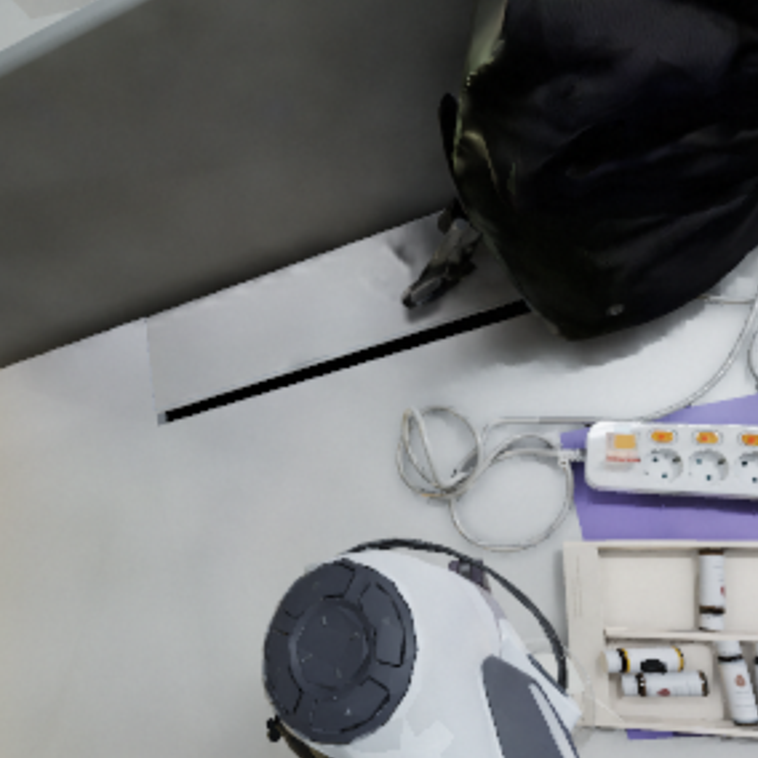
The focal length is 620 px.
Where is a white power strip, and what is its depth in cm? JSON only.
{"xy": [617, 447], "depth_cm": 66.3}
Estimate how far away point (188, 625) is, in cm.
81.8
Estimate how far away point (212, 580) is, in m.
0.82
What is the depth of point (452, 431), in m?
0.76
